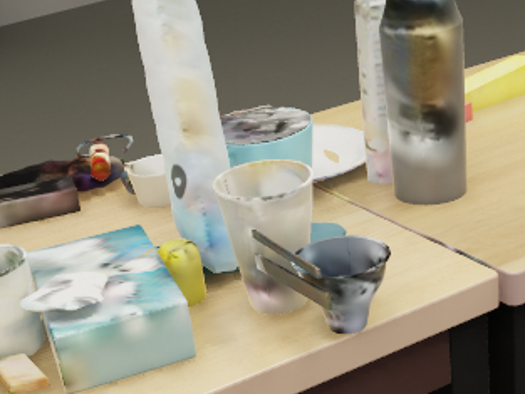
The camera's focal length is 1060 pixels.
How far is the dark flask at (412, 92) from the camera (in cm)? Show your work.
Real size ≈ 8.9 cm
Edges: (384, 94), (464, 90)
Size in the image = √((464 - 384)² + (94 - 90)²) = 80 px
Distance from the camera = focal length · real size / size in the image = 1060 · 8.9 / 80 = 117.9 cm
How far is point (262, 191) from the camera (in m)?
1.035
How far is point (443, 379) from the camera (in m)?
1.079
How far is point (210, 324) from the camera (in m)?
1.017
